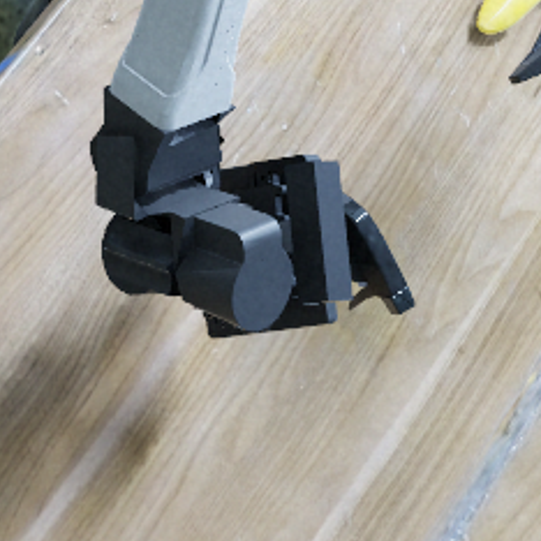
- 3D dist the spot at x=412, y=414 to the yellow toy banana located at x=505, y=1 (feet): 1.1
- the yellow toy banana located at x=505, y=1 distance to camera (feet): 11.5
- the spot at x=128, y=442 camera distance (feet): 10.5
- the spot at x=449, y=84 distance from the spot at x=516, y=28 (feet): 0.3
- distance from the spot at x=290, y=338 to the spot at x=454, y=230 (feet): 0.6
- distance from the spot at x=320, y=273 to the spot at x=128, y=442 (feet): 0.9
